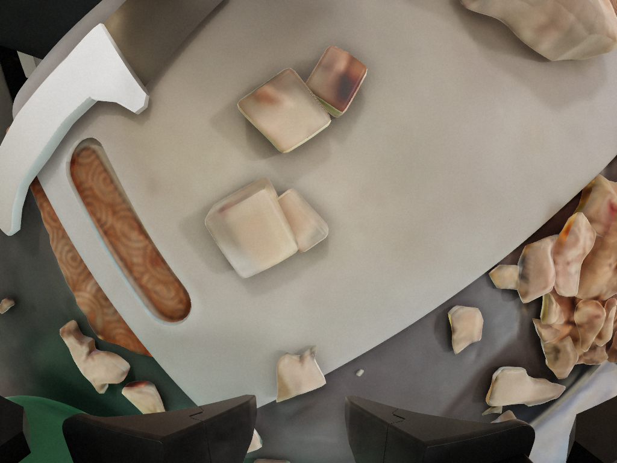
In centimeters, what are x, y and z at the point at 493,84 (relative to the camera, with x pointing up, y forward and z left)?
(7.0, 12.3, -8.8)

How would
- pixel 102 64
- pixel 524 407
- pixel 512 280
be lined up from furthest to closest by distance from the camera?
pixel 524 407 → pixel 512 280 → pixel 102 64

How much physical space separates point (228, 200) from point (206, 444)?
87mm

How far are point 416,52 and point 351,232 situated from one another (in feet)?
0.283

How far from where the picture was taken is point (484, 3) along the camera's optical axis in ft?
0.339

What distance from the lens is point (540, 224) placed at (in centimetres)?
13.5

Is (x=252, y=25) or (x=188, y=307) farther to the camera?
(x=188, y=307)

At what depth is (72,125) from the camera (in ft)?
0.413

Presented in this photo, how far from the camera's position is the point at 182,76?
0.404ft

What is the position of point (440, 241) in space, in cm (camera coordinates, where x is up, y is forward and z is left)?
(-0.5, 13.7, -6.0)

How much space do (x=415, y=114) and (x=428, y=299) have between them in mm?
84

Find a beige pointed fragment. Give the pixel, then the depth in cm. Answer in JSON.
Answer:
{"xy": [309, 378], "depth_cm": 13.9}

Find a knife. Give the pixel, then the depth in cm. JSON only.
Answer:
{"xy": [100, 63], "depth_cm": 11.2}

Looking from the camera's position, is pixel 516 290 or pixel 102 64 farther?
pixel 516 290

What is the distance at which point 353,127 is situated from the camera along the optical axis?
128 millimetres

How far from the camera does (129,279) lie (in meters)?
0.146

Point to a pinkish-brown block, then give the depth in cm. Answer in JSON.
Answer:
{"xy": [329, 84], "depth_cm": 11.2}

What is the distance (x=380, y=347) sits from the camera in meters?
0.155

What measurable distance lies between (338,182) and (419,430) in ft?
0.322

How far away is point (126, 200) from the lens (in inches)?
5.47
